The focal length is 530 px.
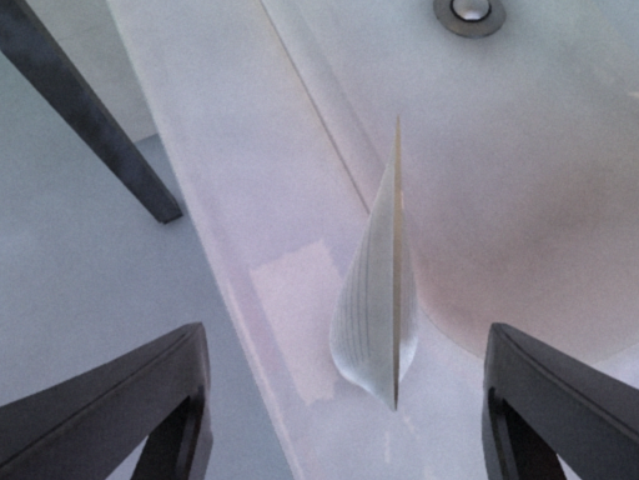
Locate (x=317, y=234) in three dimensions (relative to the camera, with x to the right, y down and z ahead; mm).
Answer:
(-1, -2, 227)

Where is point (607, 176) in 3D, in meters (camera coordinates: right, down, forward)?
(0.199, -0.044, 0.357)

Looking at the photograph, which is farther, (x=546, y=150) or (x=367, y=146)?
(x=546, y=150)

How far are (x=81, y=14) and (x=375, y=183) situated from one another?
0.646 metres

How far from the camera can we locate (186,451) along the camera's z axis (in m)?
0.092

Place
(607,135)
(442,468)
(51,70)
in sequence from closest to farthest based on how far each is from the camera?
1. (442,468)
2. (607,135)
3. (51,70)

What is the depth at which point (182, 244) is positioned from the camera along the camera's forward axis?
994mm

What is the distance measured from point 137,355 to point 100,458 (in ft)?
0.069

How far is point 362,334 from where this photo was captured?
0.112m

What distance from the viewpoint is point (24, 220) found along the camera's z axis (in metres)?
1.026

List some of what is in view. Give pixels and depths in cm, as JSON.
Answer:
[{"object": "white container", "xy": [378, 289], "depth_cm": 10.1}]

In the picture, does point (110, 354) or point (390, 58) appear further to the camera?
point (110, 354)

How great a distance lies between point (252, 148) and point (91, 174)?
911mm

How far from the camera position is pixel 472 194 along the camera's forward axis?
1.181ft

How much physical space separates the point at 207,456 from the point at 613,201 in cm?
33.6

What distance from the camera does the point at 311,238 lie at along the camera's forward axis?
0.227 m

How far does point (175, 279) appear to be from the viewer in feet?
3.191

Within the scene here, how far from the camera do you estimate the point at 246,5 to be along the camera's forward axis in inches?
10.62
